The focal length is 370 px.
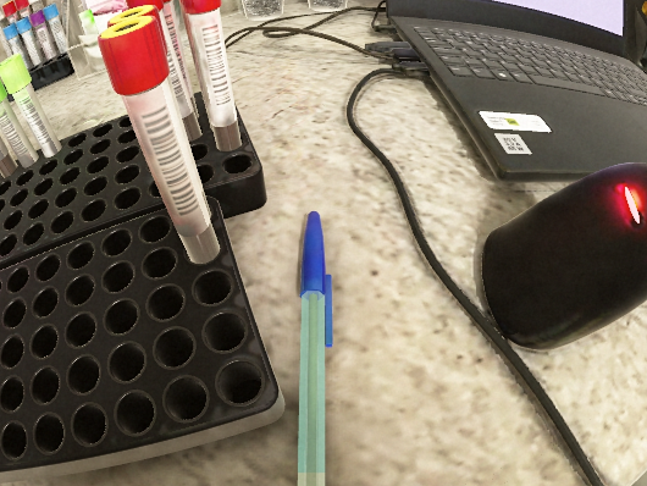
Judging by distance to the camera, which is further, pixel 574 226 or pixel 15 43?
pixel 15 43

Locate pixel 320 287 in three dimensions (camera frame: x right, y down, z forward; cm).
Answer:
(-0.1, 1.7, 13.9)

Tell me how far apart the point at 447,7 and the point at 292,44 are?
17.6 cm

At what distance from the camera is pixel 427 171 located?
0.645 ft

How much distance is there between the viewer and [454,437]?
0.371 ft

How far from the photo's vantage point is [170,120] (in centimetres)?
8.7

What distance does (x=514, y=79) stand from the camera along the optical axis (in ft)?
0.800

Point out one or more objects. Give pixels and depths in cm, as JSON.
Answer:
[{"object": "black tube rack", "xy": [84, 333], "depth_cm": 12.3}, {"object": "teal pen", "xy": [310, 332], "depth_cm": 12.9}, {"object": "black barcode scanner", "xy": [565, 285], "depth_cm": 11.2}, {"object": "red capped tube", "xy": [175, 172], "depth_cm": 9.8}]

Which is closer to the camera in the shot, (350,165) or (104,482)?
(104,482)

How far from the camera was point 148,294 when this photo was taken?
12.2 cm

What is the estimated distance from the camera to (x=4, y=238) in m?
0.138

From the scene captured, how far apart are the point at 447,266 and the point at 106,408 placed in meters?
0.146

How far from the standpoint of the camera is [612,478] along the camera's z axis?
0.311 feet

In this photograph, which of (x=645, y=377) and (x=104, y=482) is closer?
(x=104, y=482)

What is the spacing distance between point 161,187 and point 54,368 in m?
0.078

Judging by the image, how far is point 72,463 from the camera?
0.281ft

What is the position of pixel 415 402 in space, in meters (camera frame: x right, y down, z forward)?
(0.034, 0.057, 0.122)

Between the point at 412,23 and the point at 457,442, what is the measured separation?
0.347 metres
